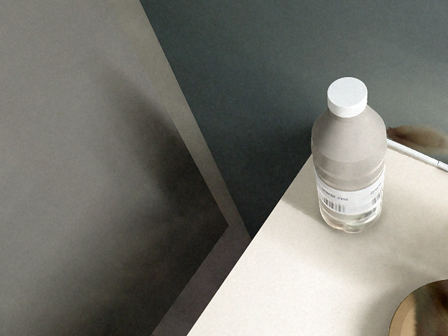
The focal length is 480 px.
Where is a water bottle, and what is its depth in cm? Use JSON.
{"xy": [355, 142], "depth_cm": 39.0}
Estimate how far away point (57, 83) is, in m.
0.710
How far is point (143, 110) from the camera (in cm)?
88.9
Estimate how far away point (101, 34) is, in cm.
73.7
